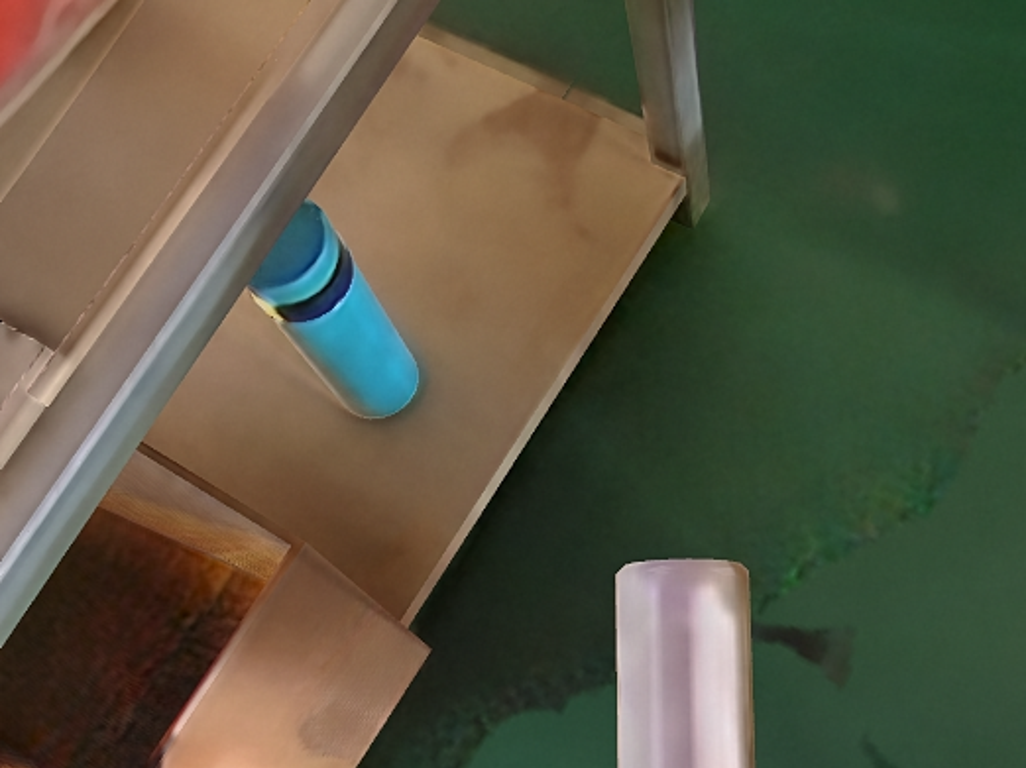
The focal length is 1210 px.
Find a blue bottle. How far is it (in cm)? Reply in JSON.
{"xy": [356, 358], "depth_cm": 81.2}
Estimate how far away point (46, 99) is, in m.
0.407
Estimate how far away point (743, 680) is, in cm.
14.0
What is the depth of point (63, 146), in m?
0.463
